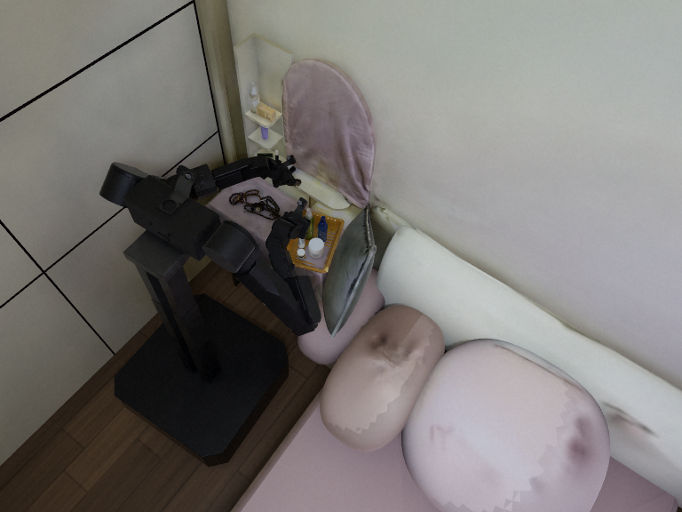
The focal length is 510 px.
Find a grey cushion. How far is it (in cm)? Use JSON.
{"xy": [361, 249], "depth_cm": 183.9}
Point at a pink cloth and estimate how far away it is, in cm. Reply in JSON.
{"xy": [332, 100], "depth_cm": 179.0}
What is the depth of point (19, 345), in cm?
196.5
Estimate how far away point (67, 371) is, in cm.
232.0
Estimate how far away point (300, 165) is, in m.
2.194
